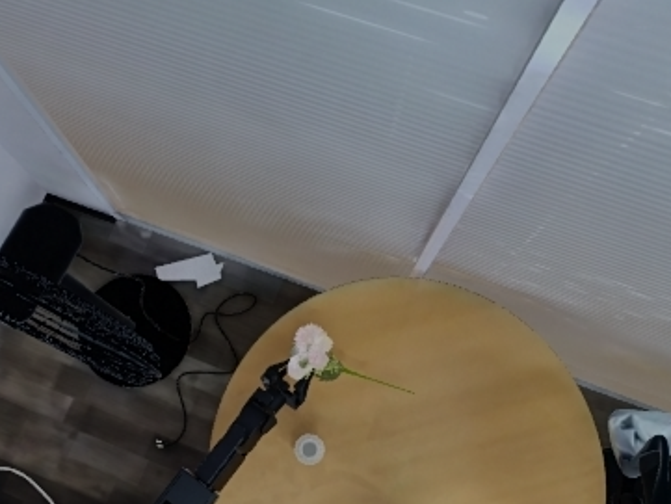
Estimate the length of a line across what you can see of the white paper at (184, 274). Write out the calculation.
Actual size: about 22.8 cm
Endpoints: (164, 280), (222, 265)
Size in pixels = sqrt((222 - 164)^2 + (280 - 265)^2) = 60 px
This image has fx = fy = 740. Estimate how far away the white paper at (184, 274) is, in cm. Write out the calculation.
Distance = focal length * actual size / size in pixels = 740 * 22.8 / 60 = 281.2 cm
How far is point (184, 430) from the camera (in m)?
2.67
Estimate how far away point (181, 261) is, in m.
2.81
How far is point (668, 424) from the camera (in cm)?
183.6
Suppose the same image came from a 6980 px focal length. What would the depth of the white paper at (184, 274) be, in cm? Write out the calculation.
Distance = focal length * actual size / size in pixels = 6980 * 22.8 / 60 = 2652.4 cm
